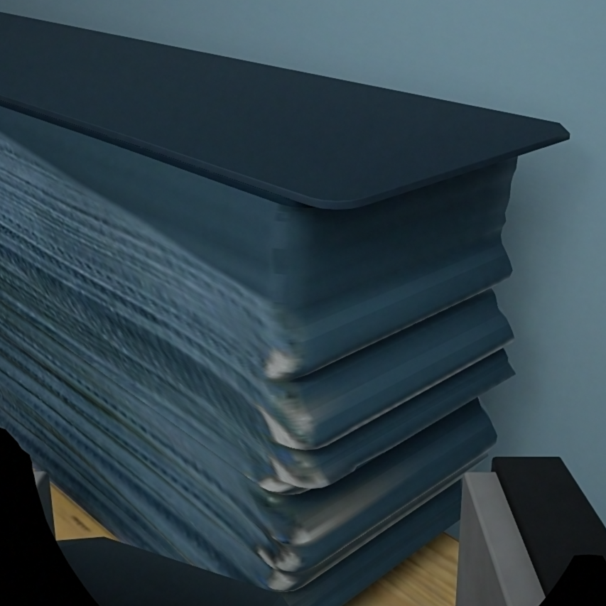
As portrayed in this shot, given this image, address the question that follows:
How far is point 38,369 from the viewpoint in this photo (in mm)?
348

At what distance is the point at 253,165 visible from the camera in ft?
0.708

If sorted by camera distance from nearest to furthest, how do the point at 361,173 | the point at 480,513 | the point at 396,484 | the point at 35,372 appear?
the point at 480,513 < the point at 361,173 < the point at 396,484 < the point at 35,372

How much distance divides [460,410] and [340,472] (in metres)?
0.073

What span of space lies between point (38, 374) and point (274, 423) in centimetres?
15.6

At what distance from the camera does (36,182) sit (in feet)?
0.976

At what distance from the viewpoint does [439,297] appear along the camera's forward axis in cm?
25.0

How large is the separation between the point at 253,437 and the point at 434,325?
0.213 ft

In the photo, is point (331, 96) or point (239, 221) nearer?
point (239, 221)

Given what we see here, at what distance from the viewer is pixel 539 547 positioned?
68 millimetres

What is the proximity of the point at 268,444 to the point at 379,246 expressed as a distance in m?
0.061

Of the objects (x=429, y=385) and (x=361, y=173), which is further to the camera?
(x=429, y=385)

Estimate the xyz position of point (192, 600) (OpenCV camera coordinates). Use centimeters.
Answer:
(-0.2, 0.6, 1.9)

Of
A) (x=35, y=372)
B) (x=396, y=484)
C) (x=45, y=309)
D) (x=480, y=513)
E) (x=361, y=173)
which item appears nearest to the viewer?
(x=480, y=513)

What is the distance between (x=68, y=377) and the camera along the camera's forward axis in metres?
0.325

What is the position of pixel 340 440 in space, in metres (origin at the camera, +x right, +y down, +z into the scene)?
(0.010, 0.038, 0.237)

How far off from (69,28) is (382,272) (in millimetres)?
279

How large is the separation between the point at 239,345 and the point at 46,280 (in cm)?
11.0

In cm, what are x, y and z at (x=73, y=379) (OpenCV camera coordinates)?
(-8.5, 2.9, 32.2)

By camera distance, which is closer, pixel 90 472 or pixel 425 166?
pixel 425 166

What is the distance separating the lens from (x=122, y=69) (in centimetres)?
33.5

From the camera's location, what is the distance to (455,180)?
0.240 meters

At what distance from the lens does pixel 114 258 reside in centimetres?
27.1
